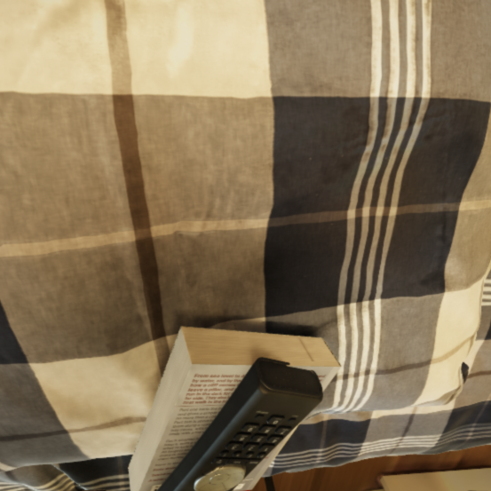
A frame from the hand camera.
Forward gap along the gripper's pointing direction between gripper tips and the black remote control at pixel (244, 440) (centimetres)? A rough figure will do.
9

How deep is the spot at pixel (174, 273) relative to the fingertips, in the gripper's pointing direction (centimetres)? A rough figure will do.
13

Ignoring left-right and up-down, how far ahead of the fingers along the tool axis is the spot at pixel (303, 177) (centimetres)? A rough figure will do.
14

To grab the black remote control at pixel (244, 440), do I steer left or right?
left

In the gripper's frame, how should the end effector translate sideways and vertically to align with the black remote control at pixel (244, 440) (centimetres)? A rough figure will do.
left: 2 / down: 9

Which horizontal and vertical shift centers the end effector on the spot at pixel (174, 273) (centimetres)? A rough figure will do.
left: 6 / up: 0

